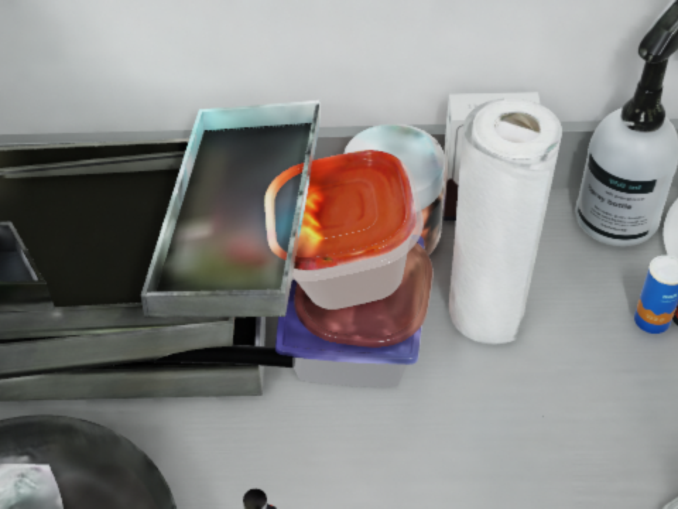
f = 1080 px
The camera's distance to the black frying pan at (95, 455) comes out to 1.095 metres.
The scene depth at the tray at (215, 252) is 1.071 metres.
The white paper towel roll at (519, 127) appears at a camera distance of 1.062 metres.
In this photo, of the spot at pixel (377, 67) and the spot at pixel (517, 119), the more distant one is the spot at pixel (377, 67).
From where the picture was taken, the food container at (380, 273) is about 1.070 metres away.
